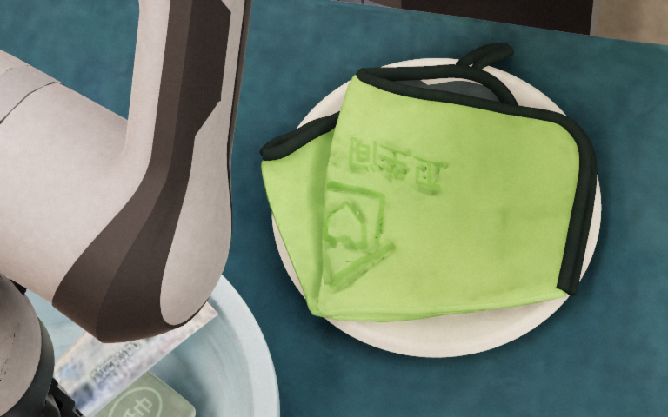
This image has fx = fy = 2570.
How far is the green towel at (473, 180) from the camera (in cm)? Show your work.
Real size ≈ 20.5 cm
Endpoints: (274, 218), (595, 157)
Apparent size = sqrt((595 - 274)^2 + (218 - 157)^2) = 327 px
Depth = focal length * real size / apparent size = 2570 * 20.5 / 327 = 161.1 cm
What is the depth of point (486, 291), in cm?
158.4
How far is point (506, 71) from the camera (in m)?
1.673
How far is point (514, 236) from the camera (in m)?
1.600
